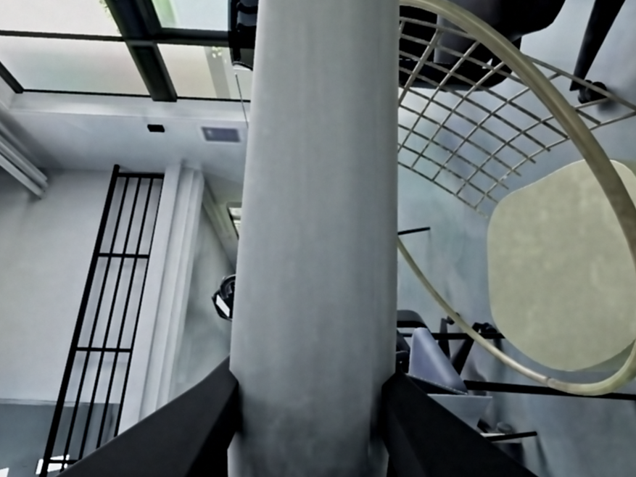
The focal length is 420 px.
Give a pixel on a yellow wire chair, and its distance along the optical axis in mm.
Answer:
(610,247), 447 mm

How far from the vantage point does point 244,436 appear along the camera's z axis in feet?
0.25

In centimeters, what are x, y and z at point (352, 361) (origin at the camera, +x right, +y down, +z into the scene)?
(0.6, 2.2, 7.4)

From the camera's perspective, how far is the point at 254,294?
77mm

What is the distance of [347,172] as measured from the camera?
0.265 ft

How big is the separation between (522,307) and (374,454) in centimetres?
61.8

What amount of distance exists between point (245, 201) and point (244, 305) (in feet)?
0.07

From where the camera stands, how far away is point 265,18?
9.4cm

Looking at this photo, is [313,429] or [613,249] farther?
[613,249]

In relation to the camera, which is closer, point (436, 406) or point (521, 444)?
point (436, 406)

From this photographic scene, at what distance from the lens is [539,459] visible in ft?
4.37

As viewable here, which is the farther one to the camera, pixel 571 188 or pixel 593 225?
pixel 571 188

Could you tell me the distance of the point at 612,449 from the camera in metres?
1.03

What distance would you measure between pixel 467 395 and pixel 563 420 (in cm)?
54.8

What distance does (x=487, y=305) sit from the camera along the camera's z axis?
1.75 metres

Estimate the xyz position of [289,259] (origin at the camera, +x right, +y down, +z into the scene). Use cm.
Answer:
(-0.5, 0.4, 7.7)

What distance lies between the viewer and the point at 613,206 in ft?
1.00

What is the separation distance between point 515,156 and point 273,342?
5.601 ft
